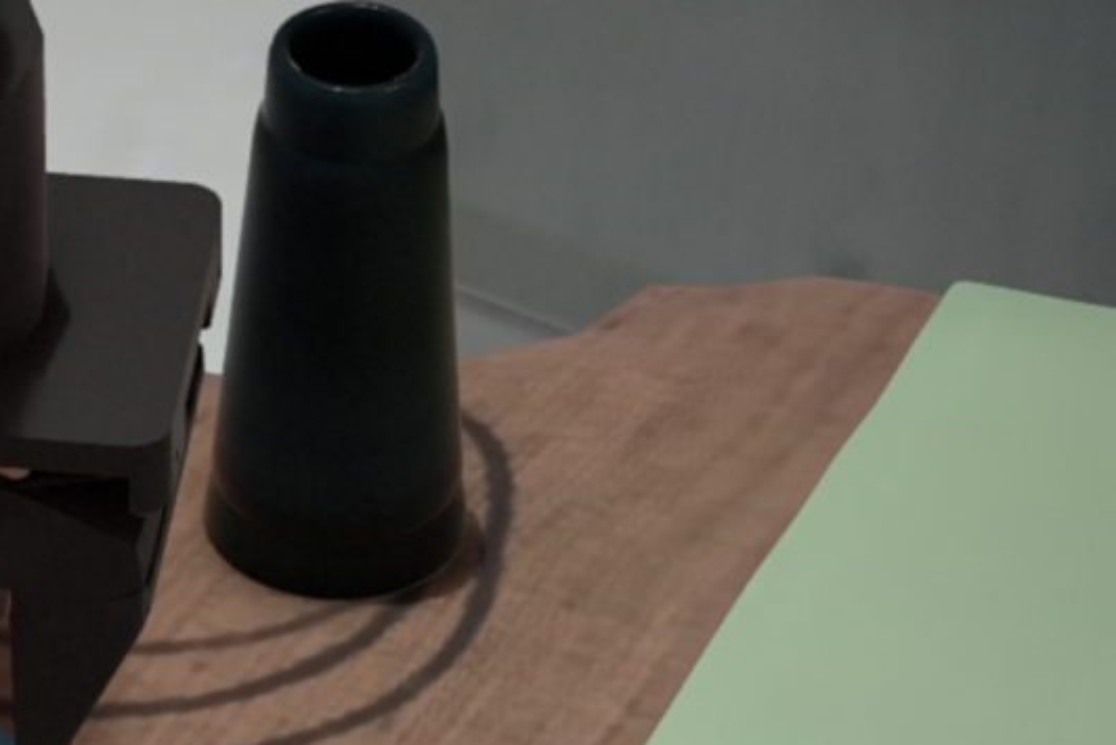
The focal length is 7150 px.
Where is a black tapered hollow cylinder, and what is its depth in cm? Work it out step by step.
Position in the image: (349, 483)
Edges: (230, 301), (455, 301)
Size in the image = 455 − 230 = 225 px
True size ≈ 3.9 cm
Depth = focal length × true size / size in the image = 7150 × 3.9 / 225 = 123.9 cm
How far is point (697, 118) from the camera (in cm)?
218.4
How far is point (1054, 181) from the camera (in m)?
2.123
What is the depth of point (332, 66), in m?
1.244
